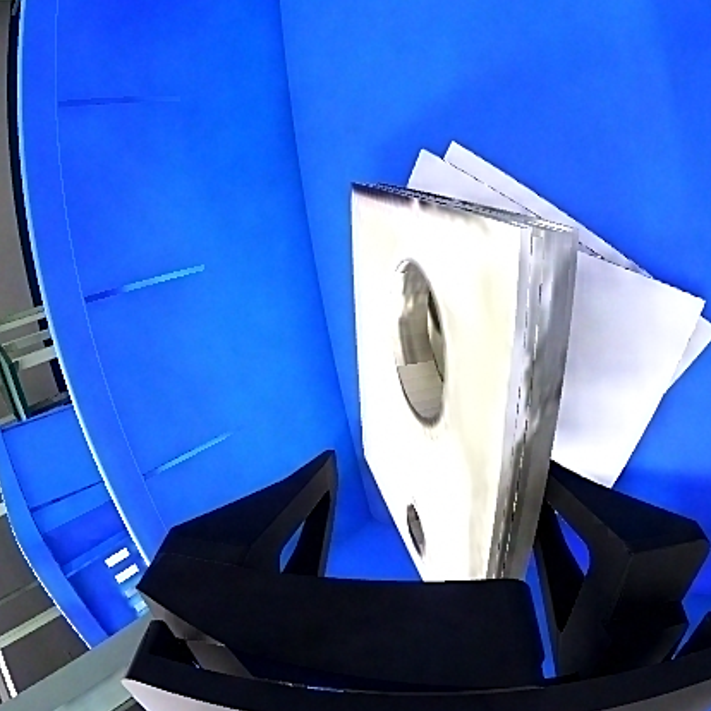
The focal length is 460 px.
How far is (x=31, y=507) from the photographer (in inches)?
15.03

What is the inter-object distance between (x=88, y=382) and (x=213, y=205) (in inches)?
4.58

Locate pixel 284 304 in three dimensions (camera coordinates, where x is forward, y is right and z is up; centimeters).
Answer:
(28.3, -4.5, 3.1)

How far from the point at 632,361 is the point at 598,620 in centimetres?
13.3

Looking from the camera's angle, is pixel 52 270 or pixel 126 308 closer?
pixel 52 270

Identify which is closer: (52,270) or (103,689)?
(52,270)

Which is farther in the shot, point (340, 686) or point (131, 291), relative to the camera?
point (131, 291)

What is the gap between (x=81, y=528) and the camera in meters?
0.387

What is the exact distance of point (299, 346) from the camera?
0.295m

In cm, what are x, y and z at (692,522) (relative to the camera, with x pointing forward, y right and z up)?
(7.1, 6.6, -3.7)

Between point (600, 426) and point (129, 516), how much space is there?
0.805 feet

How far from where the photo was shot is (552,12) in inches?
5.74

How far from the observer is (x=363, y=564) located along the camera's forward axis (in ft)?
1.031

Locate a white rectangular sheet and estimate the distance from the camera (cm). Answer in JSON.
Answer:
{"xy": [462, 160], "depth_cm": 20.1}

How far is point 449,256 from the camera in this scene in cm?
11.9

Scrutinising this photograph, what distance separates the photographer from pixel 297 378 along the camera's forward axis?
0.972ft

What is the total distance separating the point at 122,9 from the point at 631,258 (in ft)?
0.934

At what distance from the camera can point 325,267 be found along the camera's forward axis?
0.292 meters
